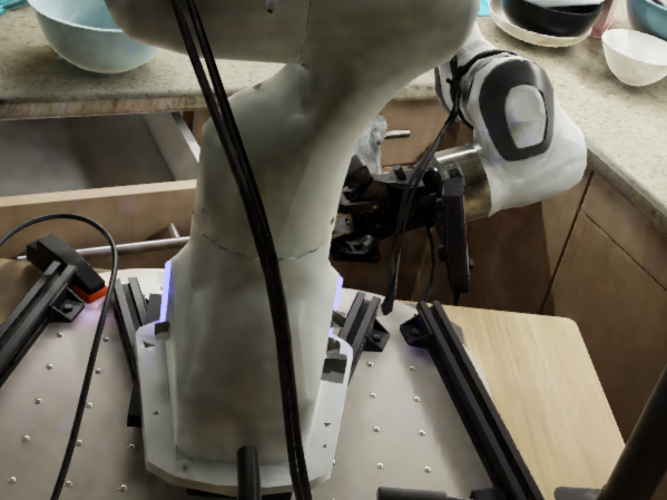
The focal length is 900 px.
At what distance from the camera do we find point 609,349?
49.23 inches

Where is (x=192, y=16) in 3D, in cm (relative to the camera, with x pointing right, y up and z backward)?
(-7.9, 13.1, -50.0)

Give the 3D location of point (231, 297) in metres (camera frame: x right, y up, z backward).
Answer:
(-0.076, -0.035, -0.675)

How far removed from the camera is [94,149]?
3.990 ft

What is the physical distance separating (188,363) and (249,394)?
0.051 m

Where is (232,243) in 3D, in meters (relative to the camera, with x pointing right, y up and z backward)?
(-0.074, 0.005, -0.661)

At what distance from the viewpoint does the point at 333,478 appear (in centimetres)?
73.0

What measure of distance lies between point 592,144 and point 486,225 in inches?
12.61

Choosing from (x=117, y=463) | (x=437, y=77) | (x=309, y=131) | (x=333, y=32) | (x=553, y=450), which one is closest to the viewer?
(x=333, y=32)

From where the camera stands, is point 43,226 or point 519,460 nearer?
point 519,460

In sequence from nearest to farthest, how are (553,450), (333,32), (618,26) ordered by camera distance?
(333,32) < (553,450) < (618,26)

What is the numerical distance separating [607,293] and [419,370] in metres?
0.494

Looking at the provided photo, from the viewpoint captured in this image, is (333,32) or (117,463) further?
(117,463)

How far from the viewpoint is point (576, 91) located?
1.324 m

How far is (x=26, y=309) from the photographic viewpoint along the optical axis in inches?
31.60

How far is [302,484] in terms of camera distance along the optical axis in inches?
23.97

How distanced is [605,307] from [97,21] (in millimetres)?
790

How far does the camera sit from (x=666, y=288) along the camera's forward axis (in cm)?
113.7

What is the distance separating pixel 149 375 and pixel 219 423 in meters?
0.104

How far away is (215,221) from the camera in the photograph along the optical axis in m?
0.660

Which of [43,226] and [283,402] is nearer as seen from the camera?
[283,402]

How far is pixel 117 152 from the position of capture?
122.1 cm

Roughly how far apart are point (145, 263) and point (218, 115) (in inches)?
22.38
